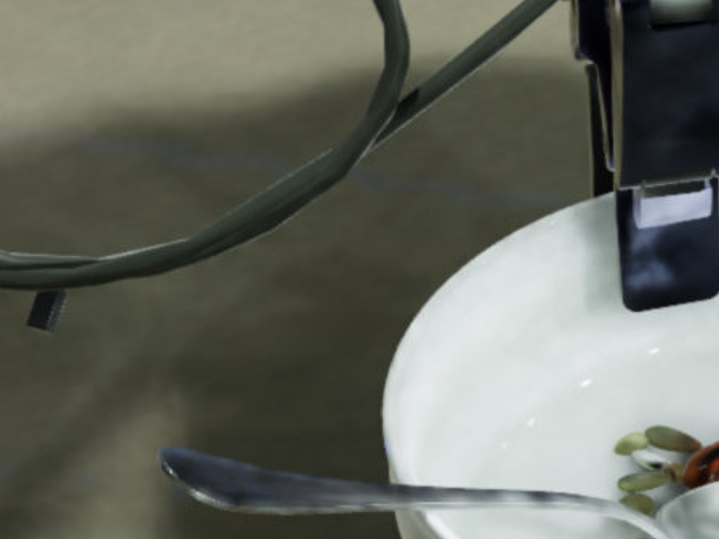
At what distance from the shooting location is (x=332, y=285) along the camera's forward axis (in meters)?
1.46

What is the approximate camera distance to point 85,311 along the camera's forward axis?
1.46m

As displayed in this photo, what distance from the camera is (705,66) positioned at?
128.4 cm

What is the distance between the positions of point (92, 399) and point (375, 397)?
6.8 centimetres

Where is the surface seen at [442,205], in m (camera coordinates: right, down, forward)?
(0.021, -0.016, 1.485)

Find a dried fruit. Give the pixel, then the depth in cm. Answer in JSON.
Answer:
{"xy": [708, 471], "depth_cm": 136.1}

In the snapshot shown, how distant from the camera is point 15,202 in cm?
150.0

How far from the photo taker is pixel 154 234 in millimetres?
1485

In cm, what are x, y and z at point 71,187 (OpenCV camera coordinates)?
(-7.2, -2.1, 150.3)

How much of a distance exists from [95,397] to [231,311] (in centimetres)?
4.5

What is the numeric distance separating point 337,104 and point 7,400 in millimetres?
139

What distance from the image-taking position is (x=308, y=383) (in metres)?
1.43

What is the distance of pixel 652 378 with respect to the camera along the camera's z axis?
54.30 inches

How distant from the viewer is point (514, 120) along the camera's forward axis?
1.51 m
